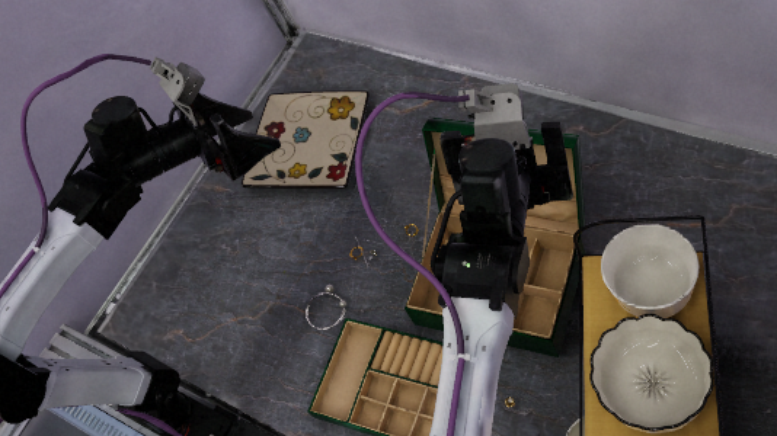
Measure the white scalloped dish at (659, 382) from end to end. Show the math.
Actual size ≈ 13.9 cm
Opposite edges: (600, 335), (702, 409)
Apparent size = √((702 - 600)² + (409 - 335)²) = 126 px
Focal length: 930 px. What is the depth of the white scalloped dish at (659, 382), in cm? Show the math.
Distance = focal length · actual size / apparent size = 930 · 13.9 / 126 = 102.6 cm
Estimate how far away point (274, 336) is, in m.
1.51
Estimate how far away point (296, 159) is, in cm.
170.1
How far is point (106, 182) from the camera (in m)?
1.18
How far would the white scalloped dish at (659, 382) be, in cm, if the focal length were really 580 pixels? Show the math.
Distance = focal length · actual size / apparent size = 580 · 13.9 / 126 = 64.0 cm
